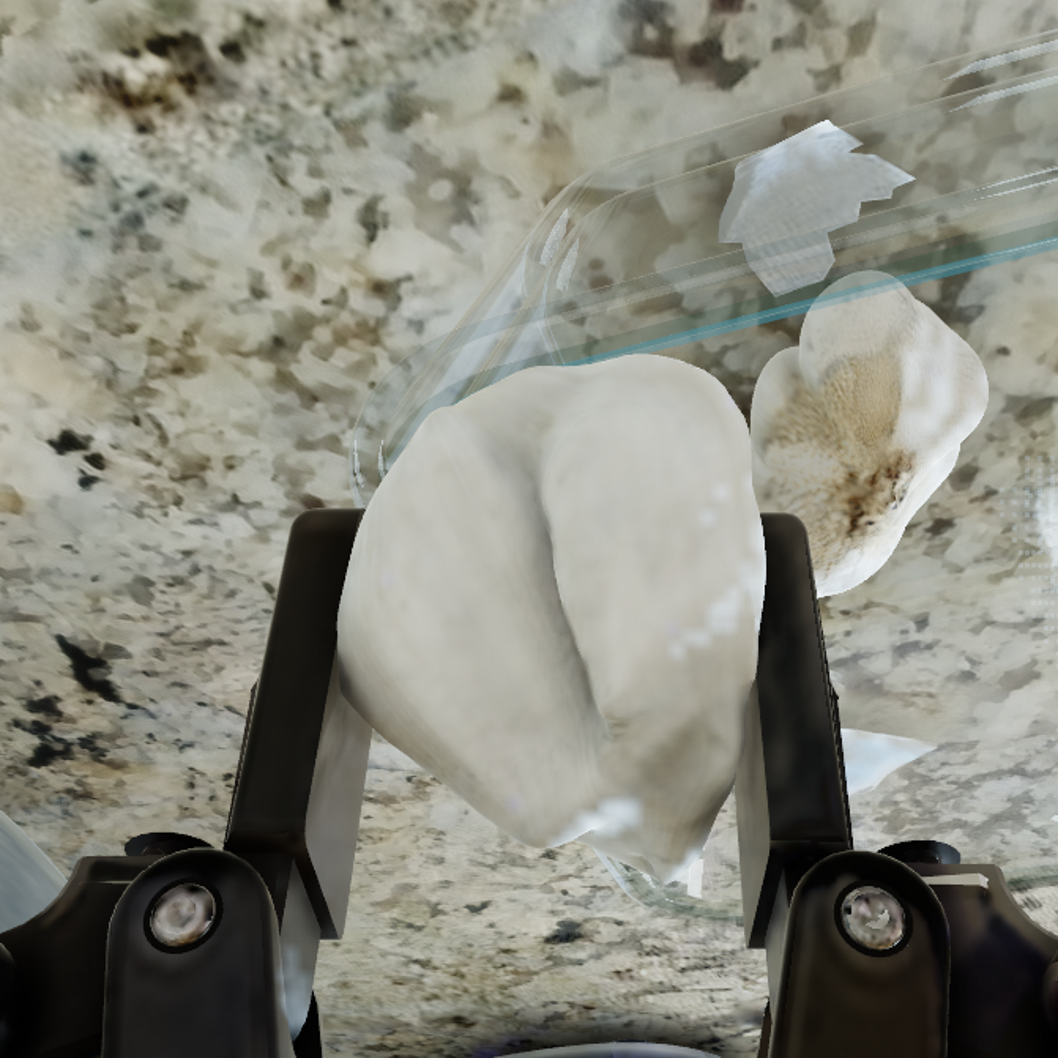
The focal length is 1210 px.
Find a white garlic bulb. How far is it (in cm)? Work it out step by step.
Position in the image: (473, 623)
Edge pixels: (495, 824), (638, 354)
Span in pixels = √((638 − 495)² + (824 − 354)²) = 491 px
Actual span ≈ 4.5 cm
Depth = focal length × actual span ÷ span in pixels = 1210 × 4.5 ÷ 491 = 11.1 cm
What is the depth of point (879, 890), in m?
0.09
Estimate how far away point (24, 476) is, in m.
0.24
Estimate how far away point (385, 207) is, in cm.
19.3
